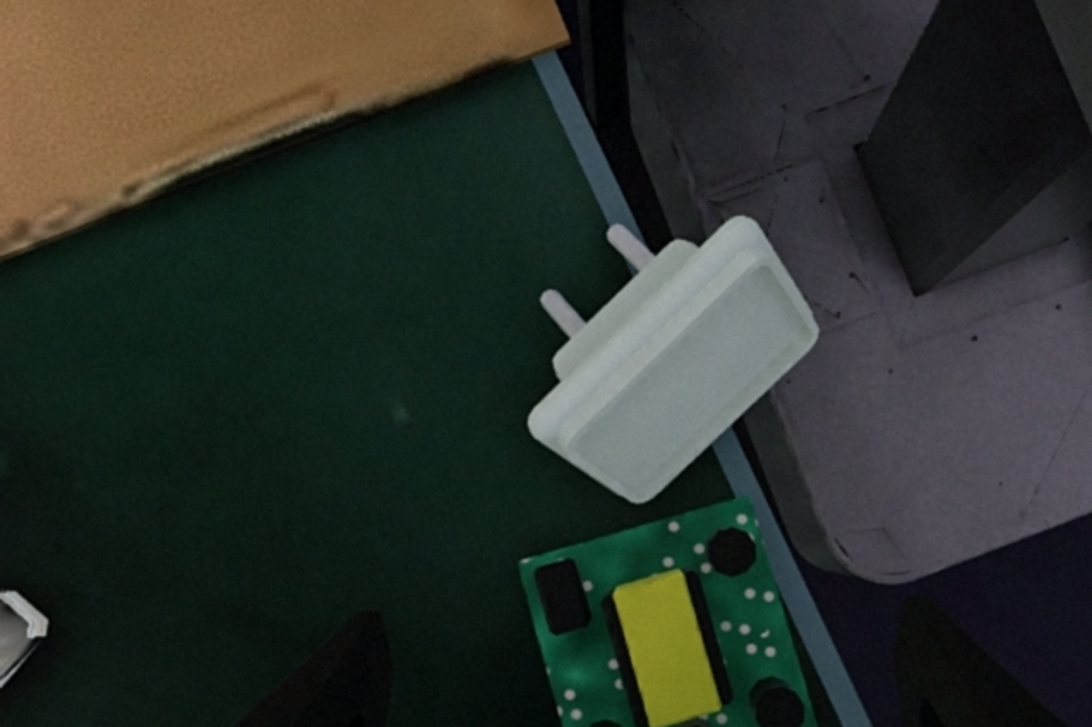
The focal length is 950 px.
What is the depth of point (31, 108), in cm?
18.8
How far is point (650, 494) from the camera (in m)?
0.175
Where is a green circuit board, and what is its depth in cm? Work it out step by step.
Location: (707, 686)
Endpoints: (550, 685), (785, 617)
Size in the image = √((785 − 550)² + (685 − 617)²) = 245 px
Real size ≈ 4.6 cm
Distance = focal length × real size ÷ size in the image = 950 × 4.6 ÷ 245 = 17.8 cm
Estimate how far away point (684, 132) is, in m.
0.701
